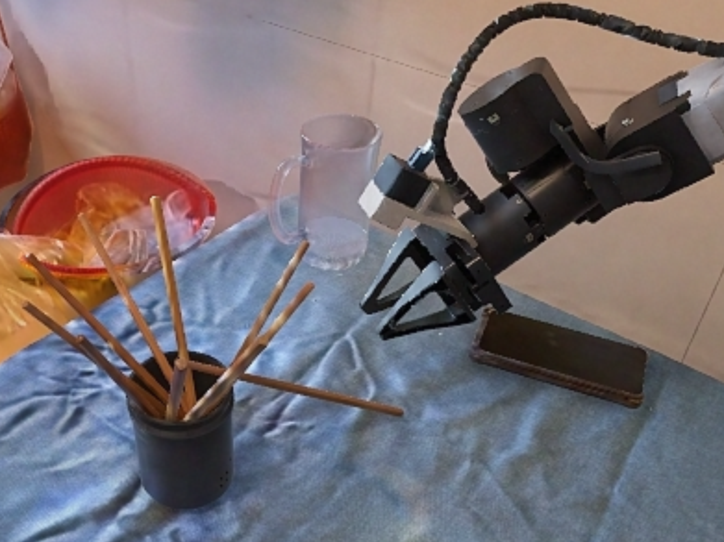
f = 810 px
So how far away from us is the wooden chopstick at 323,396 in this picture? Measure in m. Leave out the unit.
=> 0.66
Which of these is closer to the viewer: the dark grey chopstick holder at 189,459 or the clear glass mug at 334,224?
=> dark grey chopstick holder
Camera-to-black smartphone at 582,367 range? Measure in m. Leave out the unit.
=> 0.79
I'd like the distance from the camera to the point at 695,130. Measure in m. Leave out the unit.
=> 0.59
